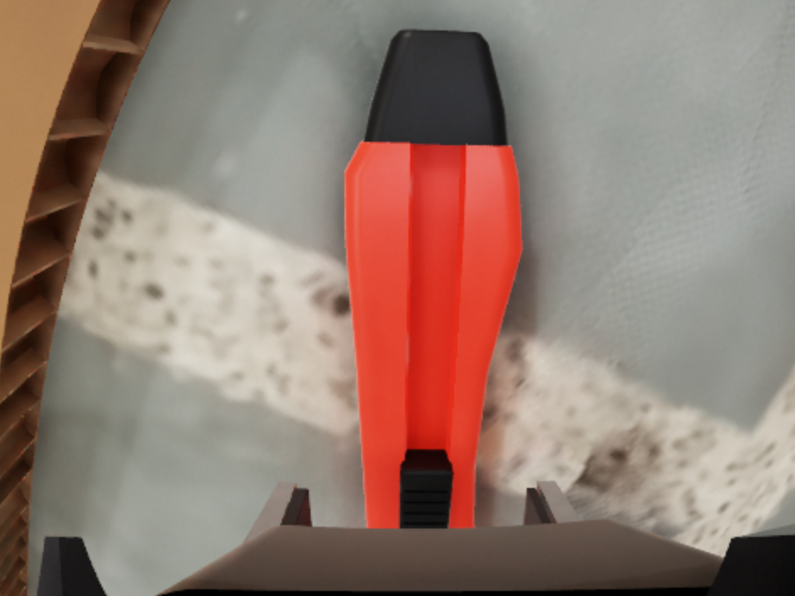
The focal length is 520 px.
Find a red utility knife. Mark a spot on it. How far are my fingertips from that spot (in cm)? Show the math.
Where the fingertips would meet: pixel (417, 512), depth ≈ 11.1 cm
Red utility knife: pixel (422, 223), depth ≈ 10.2 cm
Ahead = object depth - fingertip depth = 10.2 - 11.1 = -0.9 cm
Right of the fingertips ≈ 0.1 cm
Down from the fingertips ≈ -6.2 cm
Total distance = sqrt(ahead^2 + right^2 + down^2) = sqrt((-0.9)^2 + 0.1^2 + (-6.2)^2) = 6.3 cm
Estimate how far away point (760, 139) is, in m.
0.103
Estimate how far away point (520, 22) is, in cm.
9.6
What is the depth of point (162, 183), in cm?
10.9
